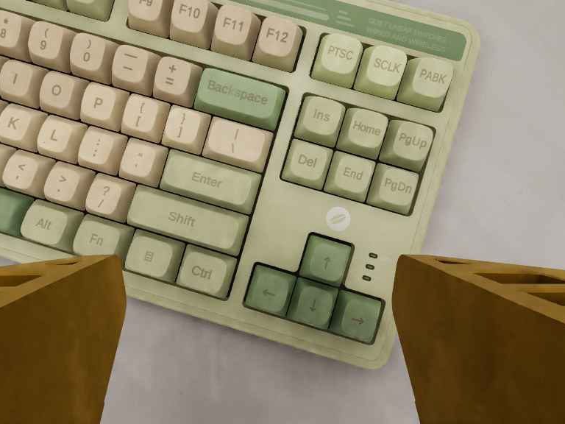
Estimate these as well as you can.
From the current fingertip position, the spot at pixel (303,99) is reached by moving 20 millimeters to the right, 21 millimeters up and 109 millimeters forward.
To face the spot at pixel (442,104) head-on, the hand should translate 79 millimeters to the right and 20 millimeters up.
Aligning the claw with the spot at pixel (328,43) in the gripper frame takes 28 millimeters to the right and 44 millimeters up.
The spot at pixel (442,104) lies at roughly 170 millimeters from the camera.
